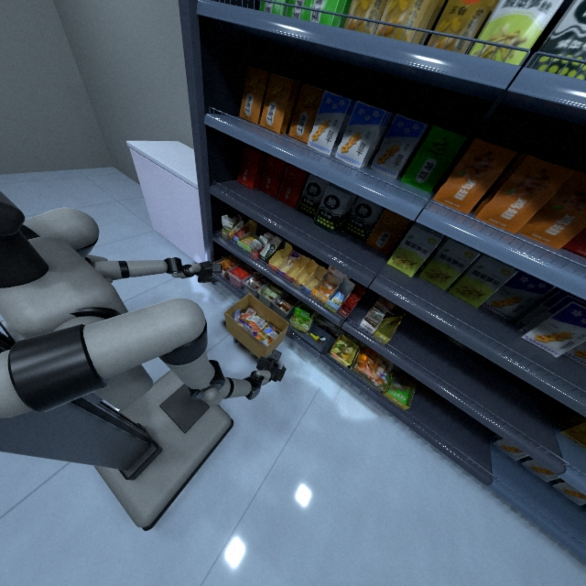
How do the brown cardboard box @ x=239, y=332 and the spot at x=377, y=47 compare, which is closer to the camera?
A: the brown cardboard box @ x=239, y=332
B: the spot at x=377, y=47
=> B
Find the distance between the spot at x=361, y=41 and the brown cardboard box @ x=239, y=332.
A: 698 mm
B: 354 mm
C: 1375 mm
=> C
Camera distance of the spot at x=166, y=470?
A: 1465 mm
B: 523 mm
C: 2450 mm
D: 876 mm
=> D
I'd like the distance from the camera to the spot at x=413, y=126.
A: 907 mm
B: 591 mm
=> A
Depth comparison between the spot at x=361, y=41 and the spot at x=533, y=221: which is farther?
A: the spot at x=361, y=41
B: the spot at x=533, y=221
=> B
What is the distance between the camera and the spot at x=119, y=498?
A: 450 mm
B: 803 mm
=> B
Checking: how far is the spot at x=70, y=409 from my camera right now?
A: 264 mm
B: 426 mm
=> B
